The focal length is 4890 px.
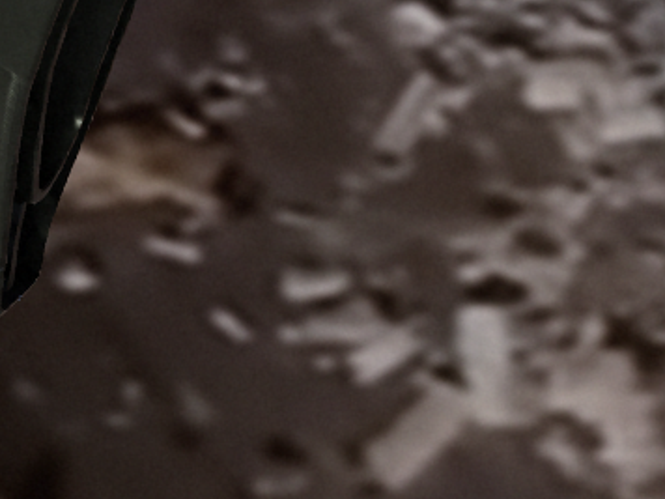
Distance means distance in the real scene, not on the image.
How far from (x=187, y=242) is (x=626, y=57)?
0.058 m

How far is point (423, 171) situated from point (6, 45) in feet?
0.375

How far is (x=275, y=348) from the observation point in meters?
0.559

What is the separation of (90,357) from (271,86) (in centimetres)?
4.5

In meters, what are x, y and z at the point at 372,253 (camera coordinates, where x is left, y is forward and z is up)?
(-0.005, 0.567, 0.000)

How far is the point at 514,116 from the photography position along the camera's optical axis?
579mm

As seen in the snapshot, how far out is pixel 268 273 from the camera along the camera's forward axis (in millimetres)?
566

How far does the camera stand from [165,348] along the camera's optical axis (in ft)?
1.837

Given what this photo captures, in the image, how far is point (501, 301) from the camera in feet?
1.842

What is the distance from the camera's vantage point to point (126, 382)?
1.828 feet

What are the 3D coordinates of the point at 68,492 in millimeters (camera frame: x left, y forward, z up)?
(30, 548, -27)

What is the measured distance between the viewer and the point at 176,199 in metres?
0.574

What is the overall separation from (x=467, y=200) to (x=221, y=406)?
0.133 ft

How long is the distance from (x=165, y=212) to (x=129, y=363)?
0.022 meters

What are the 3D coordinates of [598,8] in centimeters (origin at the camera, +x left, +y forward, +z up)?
(-3.2, 58.9, 2.9)

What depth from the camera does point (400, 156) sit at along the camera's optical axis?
1.890 feet

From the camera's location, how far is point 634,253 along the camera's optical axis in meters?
0.565
